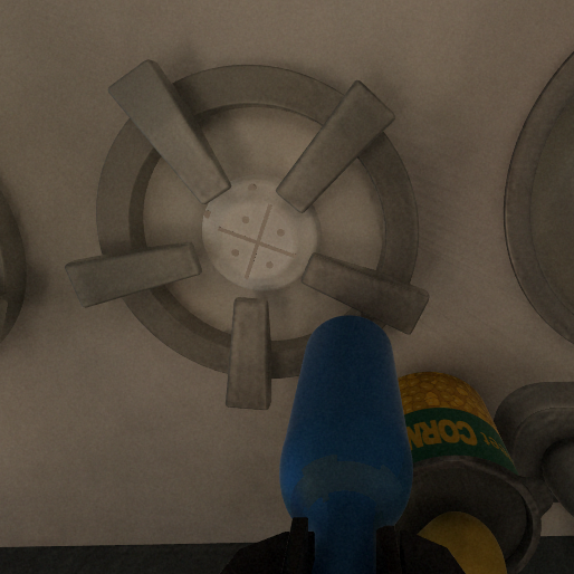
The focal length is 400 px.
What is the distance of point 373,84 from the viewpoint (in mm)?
146

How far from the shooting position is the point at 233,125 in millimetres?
161

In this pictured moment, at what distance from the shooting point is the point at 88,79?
16.6 cm

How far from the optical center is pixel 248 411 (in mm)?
212

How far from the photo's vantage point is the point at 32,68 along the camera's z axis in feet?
0.55

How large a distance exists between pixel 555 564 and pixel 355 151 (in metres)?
0.23

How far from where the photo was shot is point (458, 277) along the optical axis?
168mm

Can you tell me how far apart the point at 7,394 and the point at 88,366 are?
0.04 meters

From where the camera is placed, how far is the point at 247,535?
242 millimetres

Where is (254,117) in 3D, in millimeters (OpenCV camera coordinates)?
(-10, -69, 158)

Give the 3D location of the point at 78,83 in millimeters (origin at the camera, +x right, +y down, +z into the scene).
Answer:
(-78, -82, 167)

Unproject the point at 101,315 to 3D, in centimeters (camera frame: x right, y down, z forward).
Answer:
(-8.0, 1.0, 20.5)

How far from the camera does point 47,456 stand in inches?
9.48

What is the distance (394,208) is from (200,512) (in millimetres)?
193

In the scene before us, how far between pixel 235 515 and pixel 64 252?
0.524ft

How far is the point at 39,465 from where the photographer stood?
0.800 feet

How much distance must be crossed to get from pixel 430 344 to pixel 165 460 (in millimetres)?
148
